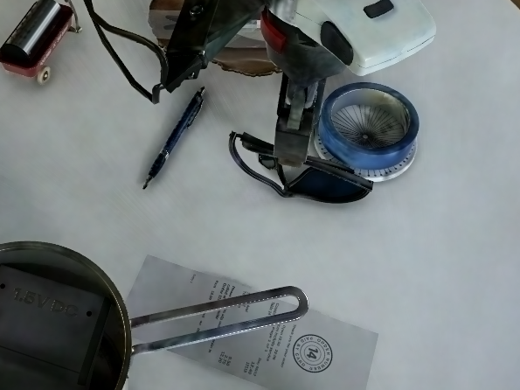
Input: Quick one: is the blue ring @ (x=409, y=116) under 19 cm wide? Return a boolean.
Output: True
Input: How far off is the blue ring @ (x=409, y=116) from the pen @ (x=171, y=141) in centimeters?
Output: 23.9 cm
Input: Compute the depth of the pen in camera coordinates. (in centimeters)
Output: 77.7 cm
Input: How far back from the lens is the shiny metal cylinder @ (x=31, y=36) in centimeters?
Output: 82.1 cm
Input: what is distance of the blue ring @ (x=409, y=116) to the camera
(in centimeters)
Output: 75.5 cm
